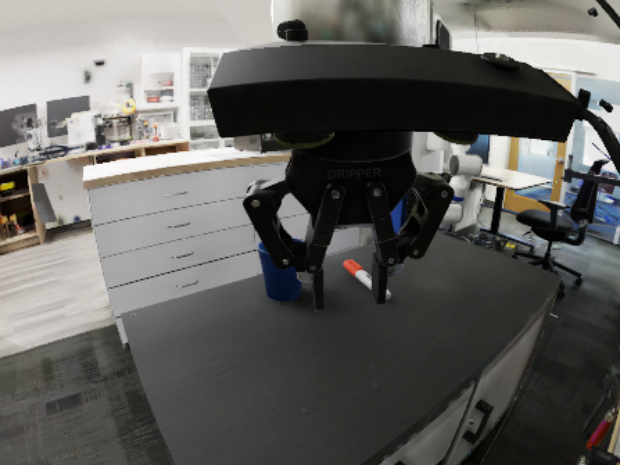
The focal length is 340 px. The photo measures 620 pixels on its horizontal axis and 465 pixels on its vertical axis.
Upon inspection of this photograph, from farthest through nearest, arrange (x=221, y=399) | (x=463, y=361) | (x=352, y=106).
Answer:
(x=463, y=361) → (x=221, y=399) → (x=352, y=106)

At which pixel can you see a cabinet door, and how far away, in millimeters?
[500,369], 437 millimeters

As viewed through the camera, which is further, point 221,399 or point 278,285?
point 278,285

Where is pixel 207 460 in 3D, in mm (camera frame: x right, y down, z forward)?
(-91, 193, 236)

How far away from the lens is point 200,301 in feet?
1.647

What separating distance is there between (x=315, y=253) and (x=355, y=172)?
0.199 ft

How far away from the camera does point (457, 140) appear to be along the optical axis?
0.121 meters

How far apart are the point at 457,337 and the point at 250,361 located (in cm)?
27.1

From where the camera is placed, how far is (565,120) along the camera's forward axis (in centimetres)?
10.0

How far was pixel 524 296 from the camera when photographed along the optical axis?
50.9 cm

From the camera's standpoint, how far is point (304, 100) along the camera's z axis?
9.5 cm

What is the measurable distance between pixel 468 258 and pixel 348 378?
0.459m

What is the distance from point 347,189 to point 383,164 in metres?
0.027

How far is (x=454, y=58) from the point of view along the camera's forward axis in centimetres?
10.7

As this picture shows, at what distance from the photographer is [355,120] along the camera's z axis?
0.333ft

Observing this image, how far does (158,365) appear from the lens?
1.158 ft

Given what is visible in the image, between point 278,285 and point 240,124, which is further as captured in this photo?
point 278,285

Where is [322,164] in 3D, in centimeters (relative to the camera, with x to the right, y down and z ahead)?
(0.7, -4.0, 19.8)
